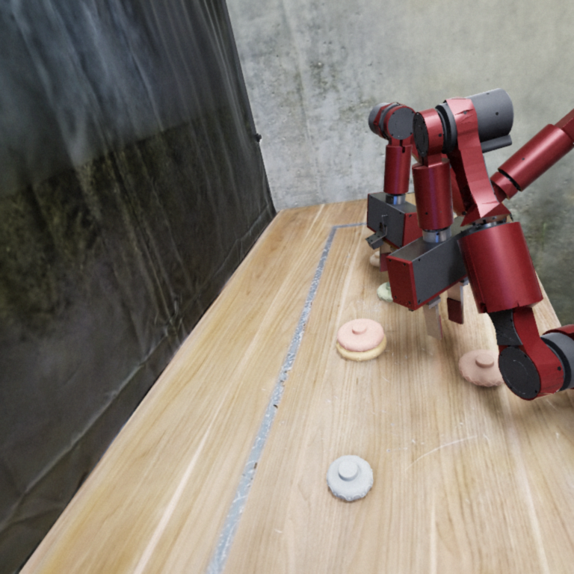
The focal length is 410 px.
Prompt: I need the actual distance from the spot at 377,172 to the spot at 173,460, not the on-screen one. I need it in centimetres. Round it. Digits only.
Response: 112

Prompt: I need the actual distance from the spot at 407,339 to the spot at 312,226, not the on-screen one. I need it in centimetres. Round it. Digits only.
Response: 66

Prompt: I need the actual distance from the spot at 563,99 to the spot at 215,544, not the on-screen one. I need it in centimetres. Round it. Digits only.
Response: 138

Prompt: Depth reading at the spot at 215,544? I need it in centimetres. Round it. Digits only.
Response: 51

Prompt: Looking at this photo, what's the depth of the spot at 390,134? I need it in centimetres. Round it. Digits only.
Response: 72

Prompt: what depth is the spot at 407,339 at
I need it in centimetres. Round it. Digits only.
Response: 75

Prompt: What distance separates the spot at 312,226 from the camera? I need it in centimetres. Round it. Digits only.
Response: 133

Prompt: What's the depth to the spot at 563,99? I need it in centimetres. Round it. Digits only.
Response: 116

